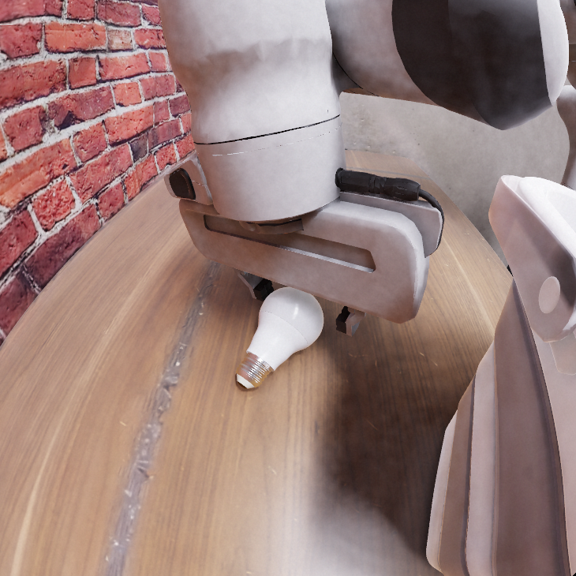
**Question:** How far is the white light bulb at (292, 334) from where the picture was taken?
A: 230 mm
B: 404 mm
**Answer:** A

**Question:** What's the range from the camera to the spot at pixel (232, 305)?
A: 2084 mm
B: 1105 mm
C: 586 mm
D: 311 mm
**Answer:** D

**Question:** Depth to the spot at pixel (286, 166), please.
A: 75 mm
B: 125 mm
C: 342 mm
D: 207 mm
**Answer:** B

